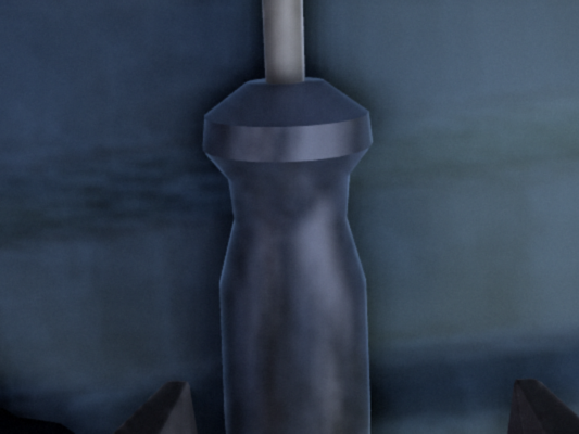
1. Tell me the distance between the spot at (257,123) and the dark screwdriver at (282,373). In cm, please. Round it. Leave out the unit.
3
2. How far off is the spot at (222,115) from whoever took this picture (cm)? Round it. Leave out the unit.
9
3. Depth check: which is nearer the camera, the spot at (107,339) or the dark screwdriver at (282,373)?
dark screwdriver at (282,373)
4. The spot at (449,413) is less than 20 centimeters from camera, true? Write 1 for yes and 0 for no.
1
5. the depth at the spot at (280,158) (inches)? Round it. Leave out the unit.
4
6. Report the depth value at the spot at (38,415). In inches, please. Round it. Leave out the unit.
5
